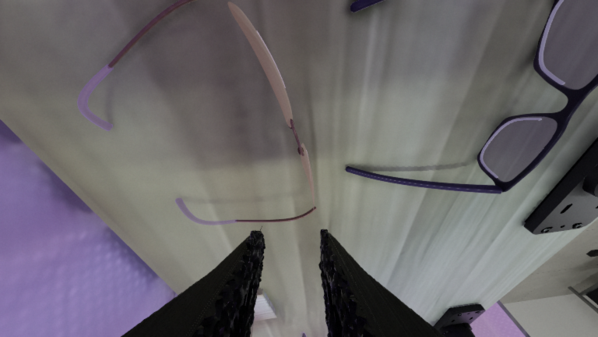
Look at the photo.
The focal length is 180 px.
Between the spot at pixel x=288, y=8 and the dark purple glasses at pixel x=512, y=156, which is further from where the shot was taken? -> the dark purple glasses at pixel x=512, y=156
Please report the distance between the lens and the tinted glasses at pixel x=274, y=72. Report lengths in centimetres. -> about 9.5 cm
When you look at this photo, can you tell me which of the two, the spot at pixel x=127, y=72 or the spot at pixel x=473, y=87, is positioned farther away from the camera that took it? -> the spot at pixel x=473, y=87
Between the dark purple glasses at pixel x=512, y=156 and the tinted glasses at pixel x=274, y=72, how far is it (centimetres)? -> about 19.0 cm
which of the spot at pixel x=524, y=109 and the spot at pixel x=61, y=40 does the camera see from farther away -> the spot at pixel x=524, y=109
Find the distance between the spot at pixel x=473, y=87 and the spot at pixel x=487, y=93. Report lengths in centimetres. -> about 1.4 cm
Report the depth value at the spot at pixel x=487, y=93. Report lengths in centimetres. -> about 13.7 cm
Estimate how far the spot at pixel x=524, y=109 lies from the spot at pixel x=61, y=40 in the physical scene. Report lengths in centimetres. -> about 31.6 cm
